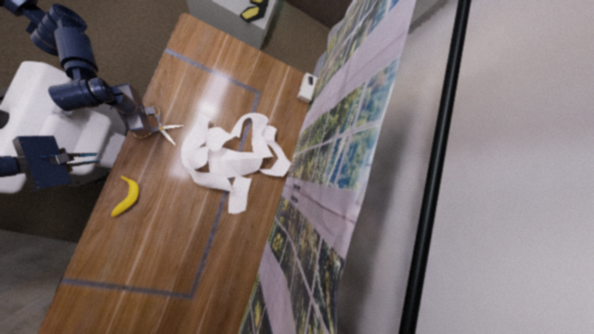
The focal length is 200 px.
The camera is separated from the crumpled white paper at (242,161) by 97.2 cm.
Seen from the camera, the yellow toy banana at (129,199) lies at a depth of 85.4 cm.
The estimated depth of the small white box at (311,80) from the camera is 112.6 cm.
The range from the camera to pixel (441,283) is 100.7 cm.
